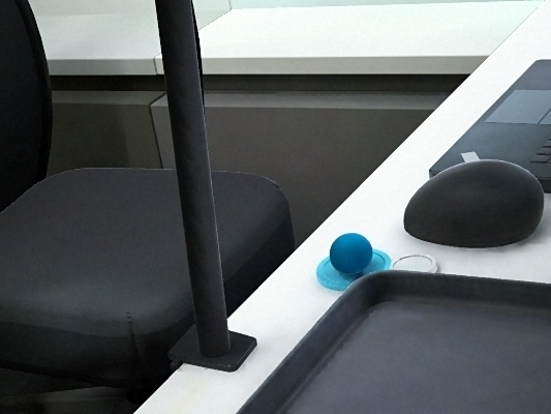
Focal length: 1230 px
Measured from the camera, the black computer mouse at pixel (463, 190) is 1.068 metres away.
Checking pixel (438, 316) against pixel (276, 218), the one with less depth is pixel (438, 316).
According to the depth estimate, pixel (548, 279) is 1.001 metres from the camera.
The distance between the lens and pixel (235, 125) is 2.221 metres.
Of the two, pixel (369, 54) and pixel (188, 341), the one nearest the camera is pixel (188, 341).
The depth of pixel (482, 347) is 0.920 metres.
